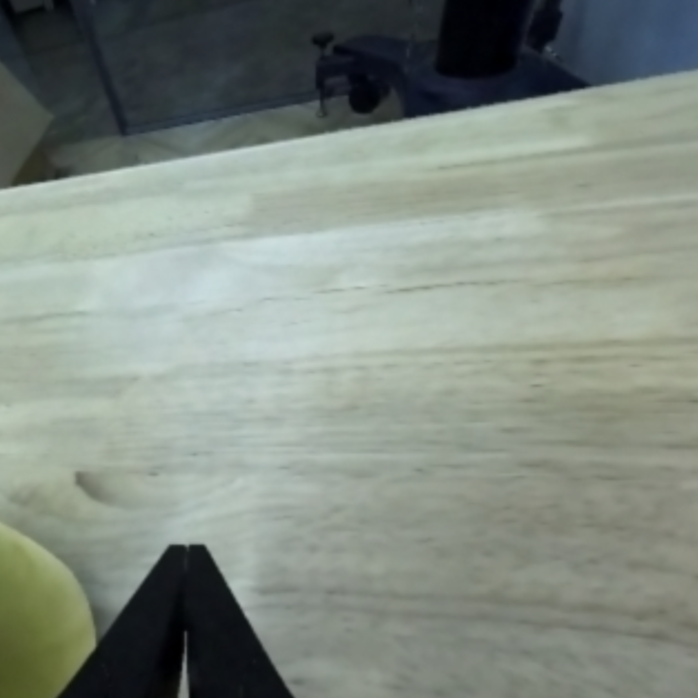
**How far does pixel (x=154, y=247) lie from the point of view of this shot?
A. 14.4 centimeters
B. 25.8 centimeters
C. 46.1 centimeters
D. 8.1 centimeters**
B. 25.8 centimeters

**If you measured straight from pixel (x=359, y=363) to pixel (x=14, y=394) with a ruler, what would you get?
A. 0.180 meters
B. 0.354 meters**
A. 0.180 meters

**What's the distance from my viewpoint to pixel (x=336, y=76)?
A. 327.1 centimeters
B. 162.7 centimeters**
B. 162.7 centimeters

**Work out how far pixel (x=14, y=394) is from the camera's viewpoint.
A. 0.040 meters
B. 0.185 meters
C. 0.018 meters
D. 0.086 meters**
B. 0.185 meters

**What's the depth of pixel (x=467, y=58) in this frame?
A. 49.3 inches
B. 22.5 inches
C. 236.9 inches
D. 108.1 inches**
A. 49.3 inches

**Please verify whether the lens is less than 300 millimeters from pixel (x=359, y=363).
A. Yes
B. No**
A. Yes

